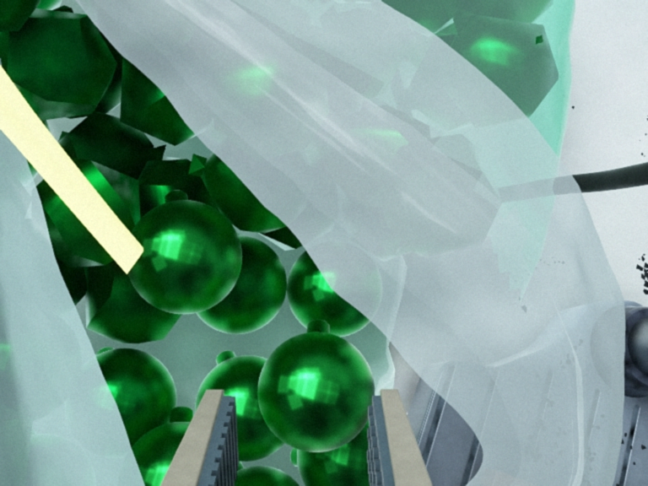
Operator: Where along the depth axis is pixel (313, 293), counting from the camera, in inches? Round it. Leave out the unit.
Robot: 10
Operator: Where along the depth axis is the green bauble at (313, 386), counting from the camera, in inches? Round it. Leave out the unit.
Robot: 8
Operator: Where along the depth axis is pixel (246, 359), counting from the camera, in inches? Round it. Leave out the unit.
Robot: 9
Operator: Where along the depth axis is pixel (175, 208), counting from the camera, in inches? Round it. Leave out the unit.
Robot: 8
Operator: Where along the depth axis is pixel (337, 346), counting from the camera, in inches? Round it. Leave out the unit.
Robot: 8
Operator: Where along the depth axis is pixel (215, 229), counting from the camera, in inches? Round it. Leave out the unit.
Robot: 8
